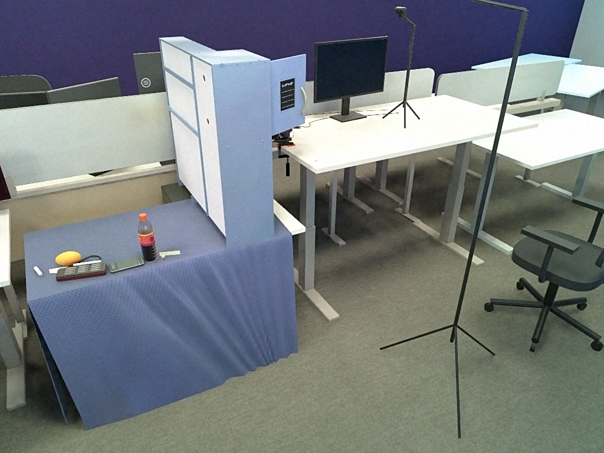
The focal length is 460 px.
sensor-to-phone @ (115, 269) distance = 1.95 metres
depth at the surface at (203, 161) = 2.15 metres
the surface at (361, 434) distance from lens = 2.11 metres
the plastic bottle @ (148, 234) distance from viewpoint = 1.95 metres
the plastic bottle @ (148, 234) → the surface at (361, 434) length = 1.31 metres
